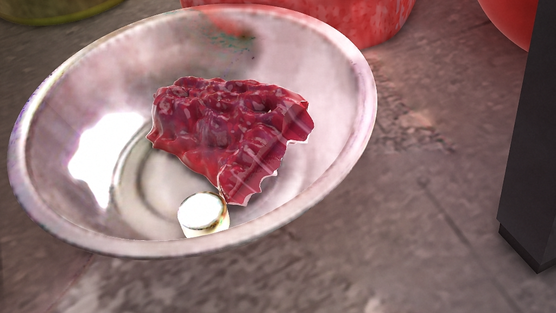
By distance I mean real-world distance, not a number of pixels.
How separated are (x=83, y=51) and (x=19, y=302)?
0.27 m

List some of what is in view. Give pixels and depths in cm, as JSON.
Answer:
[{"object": "dark red crinkled slab", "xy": [188, 119], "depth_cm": 66.8}]

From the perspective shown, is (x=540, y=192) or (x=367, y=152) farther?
(x=367, y=152)

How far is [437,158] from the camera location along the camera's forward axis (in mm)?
643

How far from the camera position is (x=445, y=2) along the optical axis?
82.1cm

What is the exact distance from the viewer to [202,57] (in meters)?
0.74

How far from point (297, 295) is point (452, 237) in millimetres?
149

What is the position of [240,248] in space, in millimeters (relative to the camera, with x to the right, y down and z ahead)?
(-34, 85, 598)

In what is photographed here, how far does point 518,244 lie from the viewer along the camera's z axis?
1.806 ft

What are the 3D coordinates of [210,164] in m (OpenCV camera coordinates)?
(-0.066, 0.008, 0.638)

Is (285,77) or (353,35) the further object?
(353,35)

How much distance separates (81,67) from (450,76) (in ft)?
1.32

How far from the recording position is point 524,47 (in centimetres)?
69.9

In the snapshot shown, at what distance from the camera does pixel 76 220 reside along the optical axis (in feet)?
1.87

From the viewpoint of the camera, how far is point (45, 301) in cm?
58.4

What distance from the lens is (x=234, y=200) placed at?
61.2 centimetres

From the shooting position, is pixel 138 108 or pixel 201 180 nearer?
pixel 201 180

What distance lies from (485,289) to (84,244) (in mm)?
328
